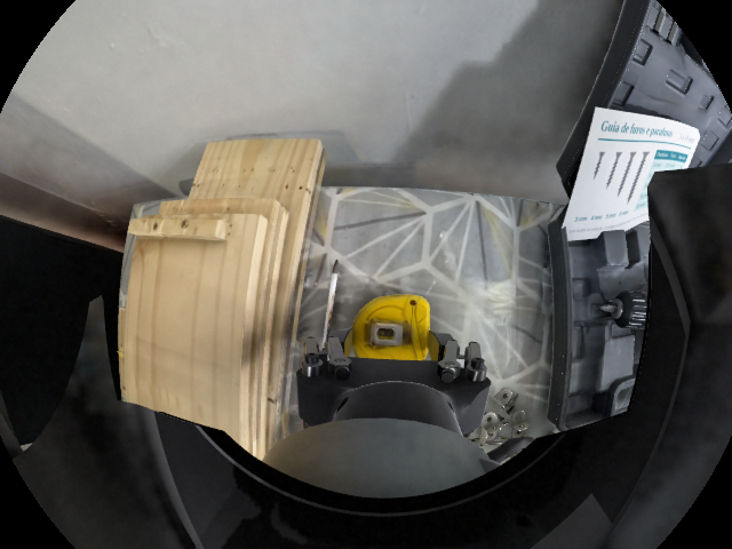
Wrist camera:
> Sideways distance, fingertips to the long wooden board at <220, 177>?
left by 174 mm
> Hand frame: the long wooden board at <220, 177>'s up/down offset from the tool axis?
up by 148 mm
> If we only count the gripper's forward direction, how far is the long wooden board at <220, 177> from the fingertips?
~13 mm
